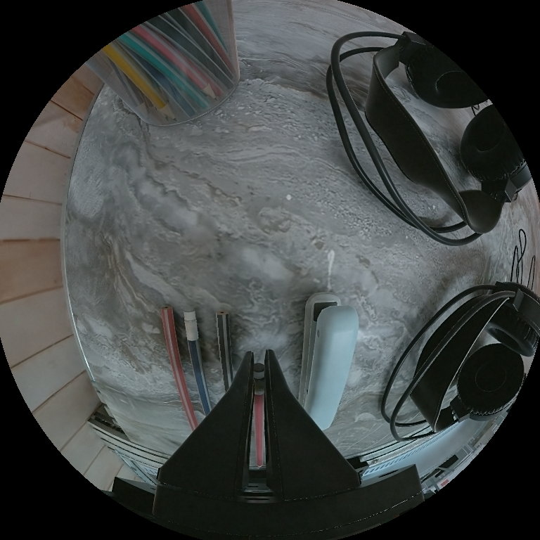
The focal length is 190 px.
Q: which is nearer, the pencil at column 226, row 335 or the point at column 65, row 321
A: pencil at column 226, row 335
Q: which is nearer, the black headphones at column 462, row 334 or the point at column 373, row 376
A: black headphones at column 462, row 334
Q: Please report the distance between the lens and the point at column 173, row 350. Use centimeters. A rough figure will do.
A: 11
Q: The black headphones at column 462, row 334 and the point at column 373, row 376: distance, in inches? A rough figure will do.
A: 3
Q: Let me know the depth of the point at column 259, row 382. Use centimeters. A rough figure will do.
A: 9
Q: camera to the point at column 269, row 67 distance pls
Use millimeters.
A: 93
